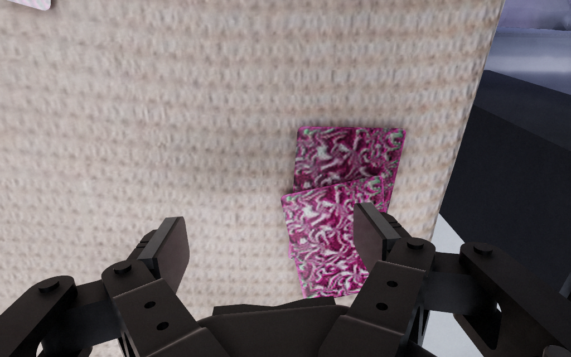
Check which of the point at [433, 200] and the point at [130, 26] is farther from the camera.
point at [433, 200]
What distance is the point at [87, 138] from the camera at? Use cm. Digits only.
16.3
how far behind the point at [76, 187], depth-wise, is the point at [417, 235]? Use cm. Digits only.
3.6
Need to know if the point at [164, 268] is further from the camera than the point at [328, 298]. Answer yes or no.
yes
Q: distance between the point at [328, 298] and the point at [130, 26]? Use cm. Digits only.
13.5
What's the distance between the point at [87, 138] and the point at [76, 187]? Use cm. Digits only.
3.0
